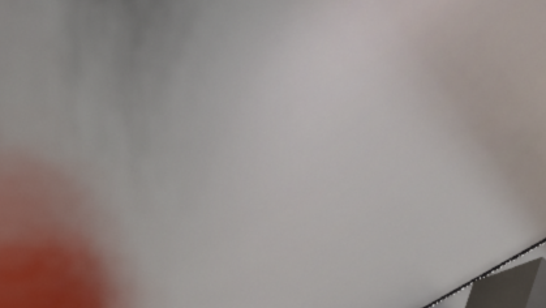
viewer distance to the point at (343, 61) = 1149 mm
lens-to-point at (248, 11) distance = 1102 mm
the point at (241, 31) z-depth = 1107 mm
the point at (31, 158) or the point at (491, 212) farther away = the point at (491, 212)
